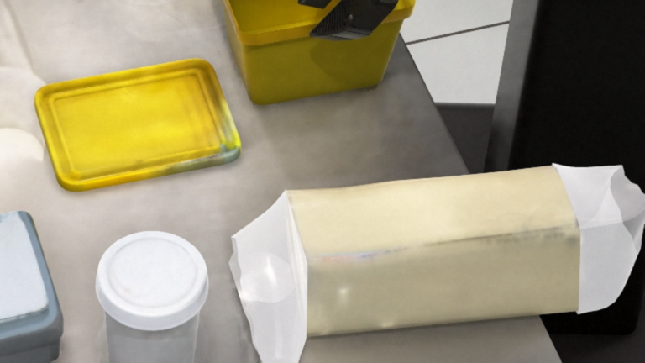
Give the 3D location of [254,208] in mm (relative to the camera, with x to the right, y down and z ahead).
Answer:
(-56, 22, 2039)

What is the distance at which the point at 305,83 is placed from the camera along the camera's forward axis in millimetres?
2098

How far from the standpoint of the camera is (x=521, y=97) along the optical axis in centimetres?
249.2

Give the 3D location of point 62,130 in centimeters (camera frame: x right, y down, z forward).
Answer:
(-21.7, -4.2, 207.2)

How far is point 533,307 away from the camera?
197.0 cm

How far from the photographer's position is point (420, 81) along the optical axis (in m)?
2.141

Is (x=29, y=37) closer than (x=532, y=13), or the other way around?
(x=29, y=37)

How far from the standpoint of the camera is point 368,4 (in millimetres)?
1964

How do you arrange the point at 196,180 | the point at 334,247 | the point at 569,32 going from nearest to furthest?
the point at 334,247, the point at 196,180, the point at 569,32

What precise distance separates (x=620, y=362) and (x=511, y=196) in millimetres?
860

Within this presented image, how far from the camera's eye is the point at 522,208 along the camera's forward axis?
1.936 m

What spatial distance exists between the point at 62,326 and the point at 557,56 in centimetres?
72.3

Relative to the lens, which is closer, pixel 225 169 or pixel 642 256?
pixel 225 169

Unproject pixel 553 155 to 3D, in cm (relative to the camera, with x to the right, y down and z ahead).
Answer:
(23.7, -2.6, 254.8)

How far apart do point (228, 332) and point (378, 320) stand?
4.66 inches

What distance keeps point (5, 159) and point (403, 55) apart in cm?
36.1

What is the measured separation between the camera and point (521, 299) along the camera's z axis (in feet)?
6.436

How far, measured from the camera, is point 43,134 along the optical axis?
2074 millimetres

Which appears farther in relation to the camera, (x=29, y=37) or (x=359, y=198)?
(x=29, y=37)

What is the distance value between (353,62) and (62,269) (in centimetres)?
30.9

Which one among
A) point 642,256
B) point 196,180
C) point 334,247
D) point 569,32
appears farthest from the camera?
point 642,256

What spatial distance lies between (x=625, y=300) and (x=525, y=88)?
36.8 cm

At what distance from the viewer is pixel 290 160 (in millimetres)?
2075
